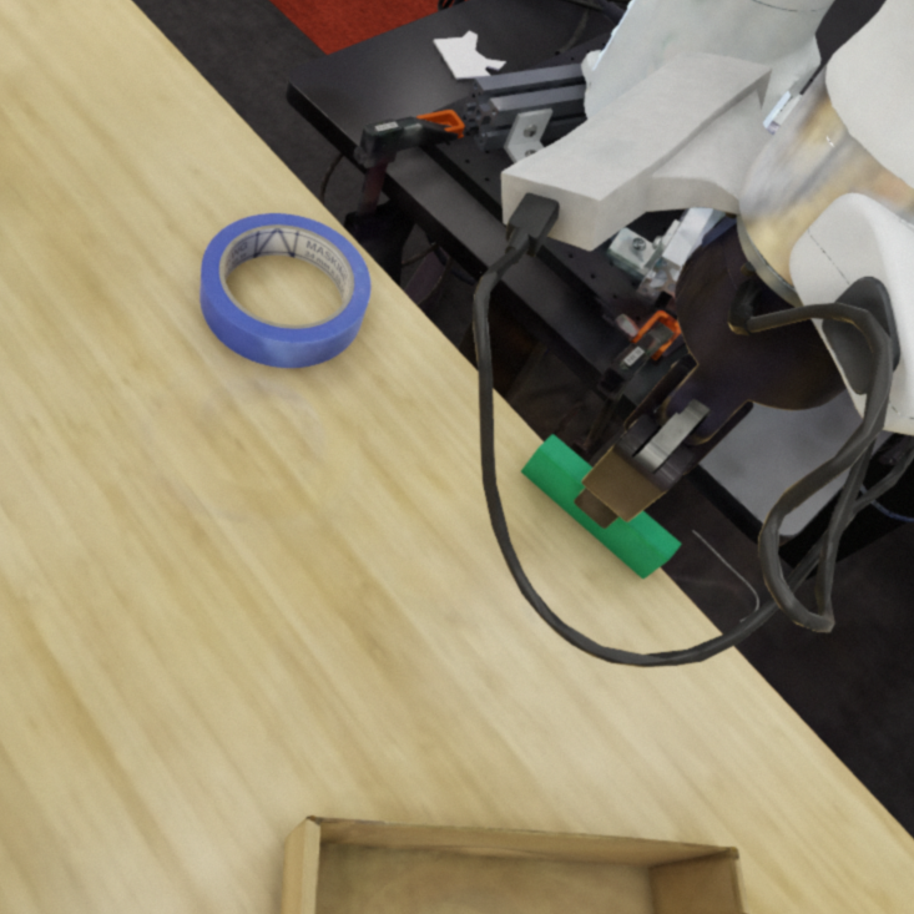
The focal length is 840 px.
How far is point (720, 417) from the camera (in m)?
0.328
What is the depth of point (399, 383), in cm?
50.5
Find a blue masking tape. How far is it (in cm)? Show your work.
Position in the image: (339, 257)
Edges: (201, 270), (365, 311)
Span in pixels = sqrt((365 - 201)^2 + (311 - 270)^2) = 169 px
Real span: about 9.9 cm
Distance from the camera = focal length * real span / span in pixels = 840 * 9.9 / 169 = 49.2 cm
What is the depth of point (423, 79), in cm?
80.8
